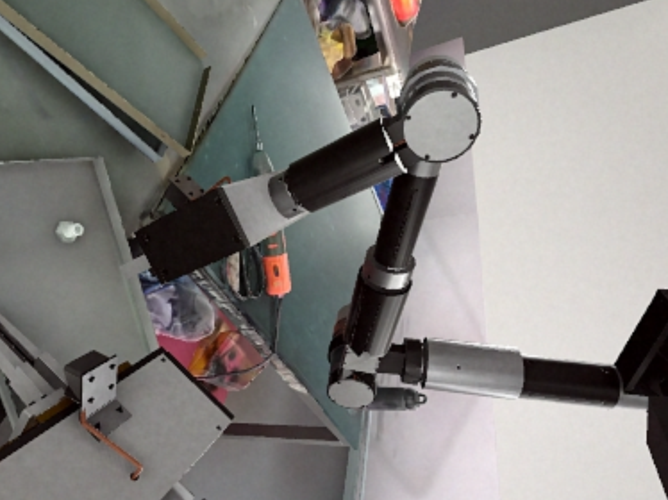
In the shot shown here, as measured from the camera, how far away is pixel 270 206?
326 mm

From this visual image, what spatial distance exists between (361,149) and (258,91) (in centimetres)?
53.1

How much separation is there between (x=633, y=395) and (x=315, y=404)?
1.699 ft

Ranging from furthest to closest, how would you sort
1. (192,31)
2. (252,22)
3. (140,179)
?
(252,22) > (192,31) > (140,179)

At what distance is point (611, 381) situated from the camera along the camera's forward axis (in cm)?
53.9

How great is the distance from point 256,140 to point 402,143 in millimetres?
473

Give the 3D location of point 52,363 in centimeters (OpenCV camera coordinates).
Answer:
(-19.5, 7.9, 29.0)

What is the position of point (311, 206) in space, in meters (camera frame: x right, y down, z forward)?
(-0.017, -0.033, 0.325)

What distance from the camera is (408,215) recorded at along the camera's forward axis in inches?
14.23

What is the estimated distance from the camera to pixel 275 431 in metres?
1.06

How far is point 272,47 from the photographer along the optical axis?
0.84 meters

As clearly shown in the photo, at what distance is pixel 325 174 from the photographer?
307mm

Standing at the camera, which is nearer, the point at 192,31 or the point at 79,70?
the point at 79,70

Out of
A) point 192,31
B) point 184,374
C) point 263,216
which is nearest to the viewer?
point 263,216

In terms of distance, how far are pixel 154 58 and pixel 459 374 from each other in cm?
50.3

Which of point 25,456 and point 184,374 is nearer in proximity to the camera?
point 25,456

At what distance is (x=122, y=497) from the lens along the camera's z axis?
24.5 centimetres

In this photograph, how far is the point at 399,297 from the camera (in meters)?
0.41

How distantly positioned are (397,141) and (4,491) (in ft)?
0.99

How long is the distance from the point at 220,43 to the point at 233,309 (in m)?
0.41

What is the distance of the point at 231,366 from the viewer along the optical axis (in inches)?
45.80

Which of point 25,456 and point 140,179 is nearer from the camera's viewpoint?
point 25,456

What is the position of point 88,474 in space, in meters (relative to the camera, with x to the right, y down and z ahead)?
(-0.143, 0.130, 0.243)
